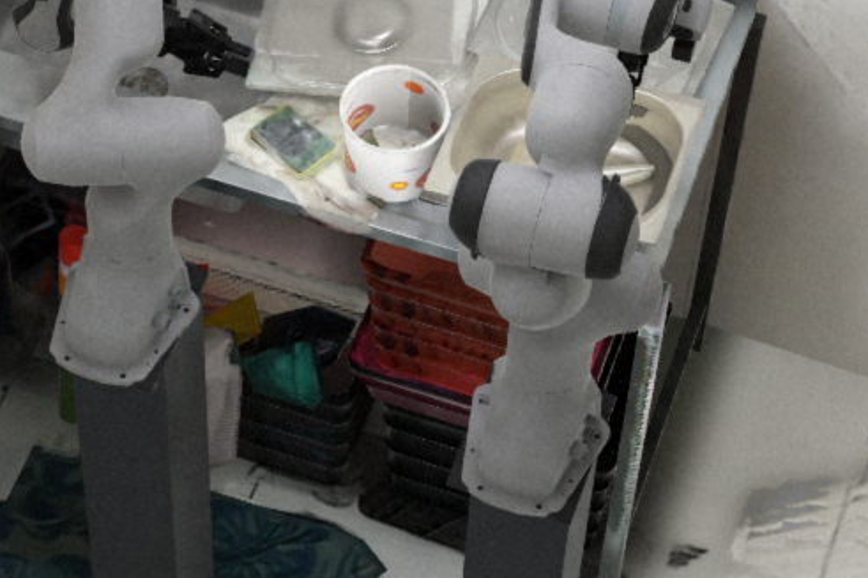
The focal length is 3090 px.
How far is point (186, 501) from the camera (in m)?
4.55
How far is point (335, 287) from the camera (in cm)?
511.1
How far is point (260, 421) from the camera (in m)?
4.92
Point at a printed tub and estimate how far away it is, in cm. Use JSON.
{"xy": [405, 112], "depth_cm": 433.2}
